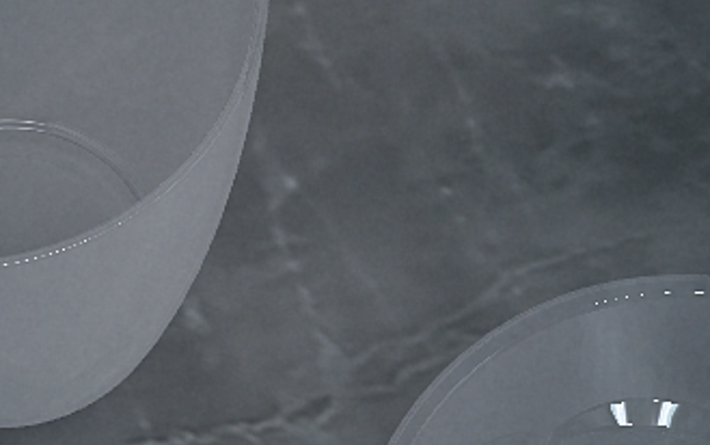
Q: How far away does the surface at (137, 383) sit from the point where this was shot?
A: 39.4 centimetres
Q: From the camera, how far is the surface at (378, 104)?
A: 41.5 centimetres
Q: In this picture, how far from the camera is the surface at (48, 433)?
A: 39.0 centimetres
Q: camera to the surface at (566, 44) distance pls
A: 42.2 centimetres
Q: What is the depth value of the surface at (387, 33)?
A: 42.0 centimetres
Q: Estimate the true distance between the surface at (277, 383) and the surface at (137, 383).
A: 2.2 centimetres
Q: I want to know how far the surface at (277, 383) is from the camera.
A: 39.6 centimetres
